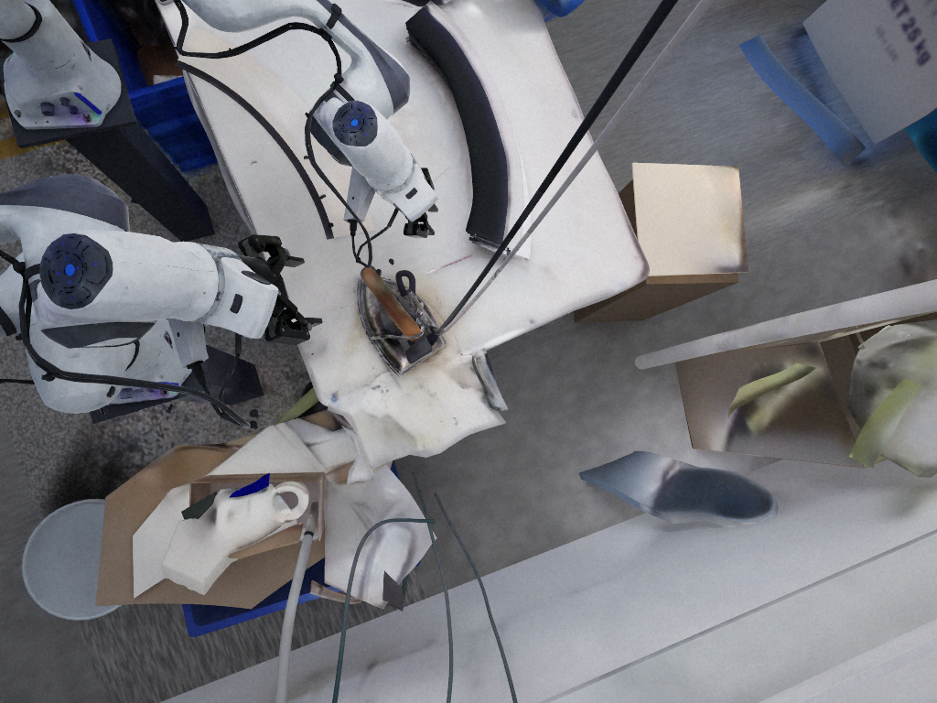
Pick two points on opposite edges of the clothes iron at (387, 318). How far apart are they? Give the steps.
Real span ~ 14.5 cm
Edge pixels: (365, 331), (422, 300)
Apparent span = sqrt((422 - 365)**2 + (331 - 300)**2) = 65 px
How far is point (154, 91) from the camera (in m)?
1.535
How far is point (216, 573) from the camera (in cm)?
124.8
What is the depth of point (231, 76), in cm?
123.7
